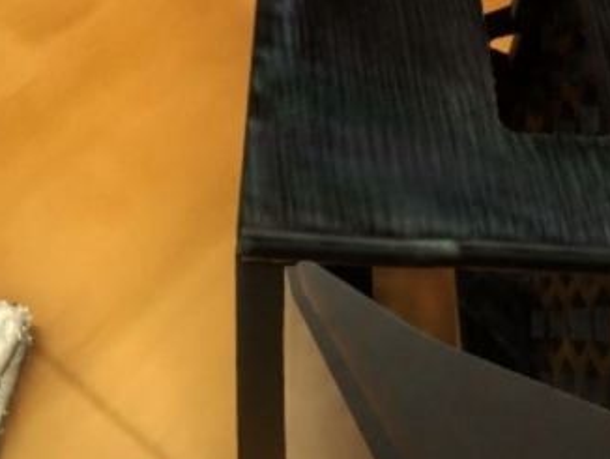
**Camera distance of the spot at (118, 281)?
(1) 56.1 cm
(2) 108.1 cm
(3) 208.6 cm
(4) 29.1 cm**
4

**Camera distance of the spot at (605, 424)?
(1) 3.9 cm
(2) 12.2 cm
(3) 6.9 cm
(4) 21.5 cm**
1

**Camera distance of the spot at (526, 295)?
(1) 7.0 cm
(2) 3.5 cm
(3) 27.6 cm
(4) 13.9 cm**
3

**Camera distance of the spot at (217, 36)?
(1) 17.4 cm
(2) 8.6 cm
(3) 35.2 cm**
3

**Camera distance of the spot at (49, 14)?
(1) 35.5 cm
(2) 58.3 cm
(3) 156.9 cm
(4) 95.7 cm**
1

